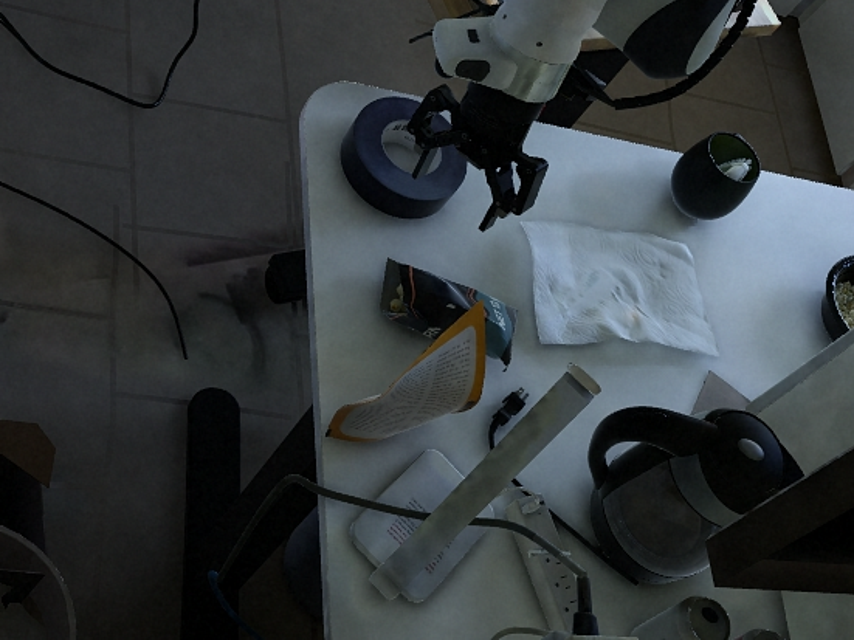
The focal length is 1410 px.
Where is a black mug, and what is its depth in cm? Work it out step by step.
Pixel: (693, 197)
Edge pixels: (680, 210), (746, 144)
Size in pixels = √((746 − 680)² + (210 − 144)²) = 93 px
Actual size ≈ 12.9 cm
Depth = focal length × actual size ÷ size in pixels = 1410 × 12.9 ÷ 93 = 195.6 cm
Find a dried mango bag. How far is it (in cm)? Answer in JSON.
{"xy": [453, 377], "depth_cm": 149.6}
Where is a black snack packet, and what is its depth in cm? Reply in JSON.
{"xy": [428, 316], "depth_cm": 163.5}
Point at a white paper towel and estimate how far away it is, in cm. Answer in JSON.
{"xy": [654, 292], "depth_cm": 188.7}
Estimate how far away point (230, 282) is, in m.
2.489
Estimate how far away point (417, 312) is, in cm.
162.8
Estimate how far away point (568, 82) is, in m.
1.405
